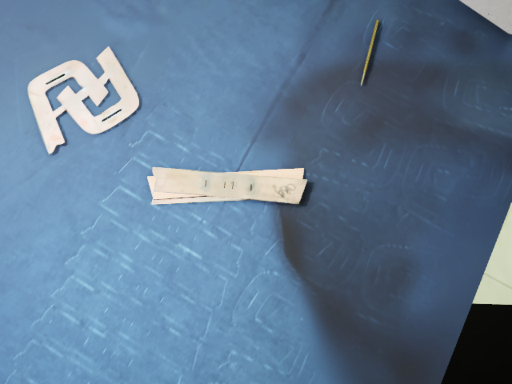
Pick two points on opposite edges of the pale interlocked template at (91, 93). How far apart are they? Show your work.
Real span: about 12.9 cm
Endpoints: (35, 117), (128, 78)
Span in pixels = sqrt((128 - 35)^2 + (117 - 78)^2) = 101 px
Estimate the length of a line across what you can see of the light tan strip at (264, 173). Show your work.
Real span: about 9.2 cm
Endpoints: (231, 173), (303, 173)
Span in pixels = 303 - 231 = 72 px
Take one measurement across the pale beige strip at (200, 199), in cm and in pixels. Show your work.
Real span: about 10.1 cm
Endpoints: (152, 201), (232, 198)
Span in pixels = sqrt((232 - 152)^2 + (201 - 198)^2) = 80 px
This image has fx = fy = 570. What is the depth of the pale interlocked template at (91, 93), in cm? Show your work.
Depth = focal length * real span / span in pixels = 570 * 12.9 / 101 = 72.8 cm
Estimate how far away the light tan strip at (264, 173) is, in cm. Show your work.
Depth = focal length * real span / span in pixels = 570 * 9.2 / 72 = 72.8 cm
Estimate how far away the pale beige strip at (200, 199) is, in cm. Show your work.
Depth = focal length * real span / span in pixels = 570 * 10.1 / 80 = 72.0 cm
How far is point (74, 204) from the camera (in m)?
0.710
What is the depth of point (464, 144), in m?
0.752
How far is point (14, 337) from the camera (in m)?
0.669
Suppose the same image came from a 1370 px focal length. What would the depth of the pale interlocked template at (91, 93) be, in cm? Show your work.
Depth = focal length * real span / span in pixels = 1370 * 12.9 / 101 = 175.0 cm
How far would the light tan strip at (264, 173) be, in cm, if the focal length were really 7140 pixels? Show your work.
Depth = focal length * real span / span in pixels = 7140 * 9.2 / 72 = 912.3 cm
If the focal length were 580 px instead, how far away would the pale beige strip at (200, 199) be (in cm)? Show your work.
Depth = focal length * real span / span in pixels = 580 * 10.1 / 80 = 73.2 cm
